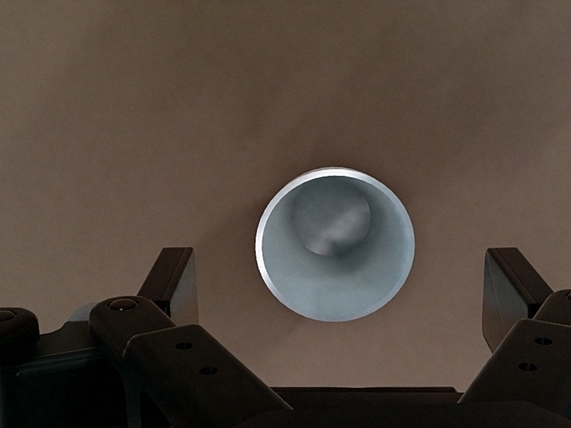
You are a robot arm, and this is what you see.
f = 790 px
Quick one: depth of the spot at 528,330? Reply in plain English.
Around 114 mm.
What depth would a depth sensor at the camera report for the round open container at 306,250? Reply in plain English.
It's about 260 mm away.
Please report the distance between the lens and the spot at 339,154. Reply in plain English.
I'd say 257 mm.
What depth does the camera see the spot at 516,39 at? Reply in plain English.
Somewhere near 247 mm.
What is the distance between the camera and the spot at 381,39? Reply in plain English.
248 mm or so.
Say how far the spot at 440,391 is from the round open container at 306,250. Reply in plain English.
Estimated: 147 mm.
